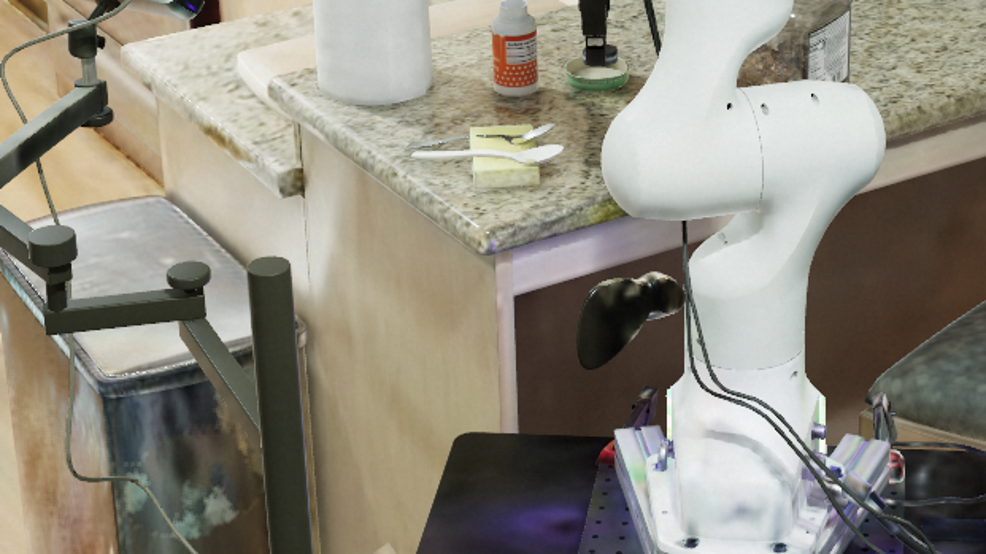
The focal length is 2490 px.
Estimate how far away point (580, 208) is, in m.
2.55
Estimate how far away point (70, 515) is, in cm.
314.1
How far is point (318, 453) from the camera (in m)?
3.08
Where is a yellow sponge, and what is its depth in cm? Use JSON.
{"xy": [504, 170], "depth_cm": 257.2}
